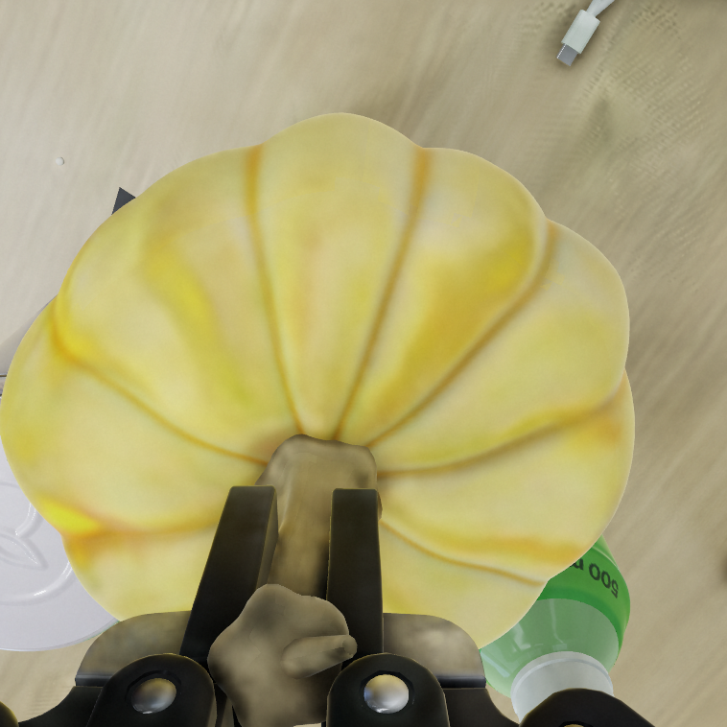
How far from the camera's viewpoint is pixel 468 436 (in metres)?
0.134

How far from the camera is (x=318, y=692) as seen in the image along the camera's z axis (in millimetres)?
82

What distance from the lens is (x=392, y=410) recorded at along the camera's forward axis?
0.133 metres

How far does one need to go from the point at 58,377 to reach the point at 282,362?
42 mm

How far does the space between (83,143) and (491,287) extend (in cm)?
28.5

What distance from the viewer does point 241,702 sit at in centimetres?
8.2

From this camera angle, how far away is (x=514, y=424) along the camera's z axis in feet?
0.444

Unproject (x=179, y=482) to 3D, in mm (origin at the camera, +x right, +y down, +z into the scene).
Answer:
(-33, 22, 139)

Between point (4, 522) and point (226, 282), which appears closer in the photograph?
point (226, 282)

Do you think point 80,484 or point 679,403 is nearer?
point 80,484

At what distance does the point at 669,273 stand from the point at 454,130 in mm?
131

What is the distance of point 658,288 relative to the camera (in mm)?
384

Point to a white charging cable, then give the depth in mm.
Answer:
[586, 22], 328 mm

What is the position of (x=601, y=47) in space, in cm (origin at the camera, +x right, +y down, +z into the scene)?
(10.6, -14.0, 33.9)

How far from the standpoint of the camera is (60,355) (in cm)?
13.8

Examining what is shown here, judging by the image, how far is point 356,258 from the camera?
12.5 centimetres

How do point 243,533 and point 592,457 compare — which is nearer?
point 243,533
